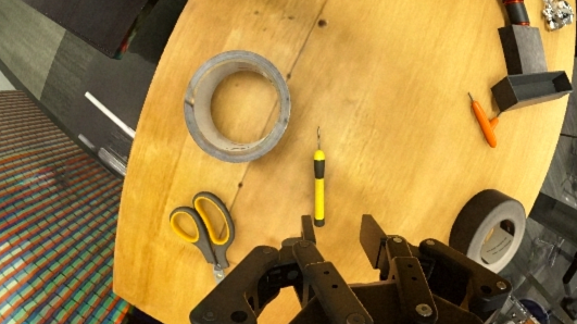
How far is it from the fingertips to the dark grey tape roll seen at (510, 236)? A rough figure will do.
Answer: 31 cm
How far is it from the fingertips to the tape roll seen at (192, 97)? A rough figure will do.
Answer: 16 cm
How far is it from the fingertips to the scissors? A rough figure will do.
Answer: 18 cm
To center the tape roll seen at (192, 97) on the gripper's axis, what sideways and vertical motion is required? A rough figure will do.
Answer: 12 cm left, 9 cm up
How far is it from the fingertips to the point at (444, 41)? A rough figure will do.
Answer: 25 cm
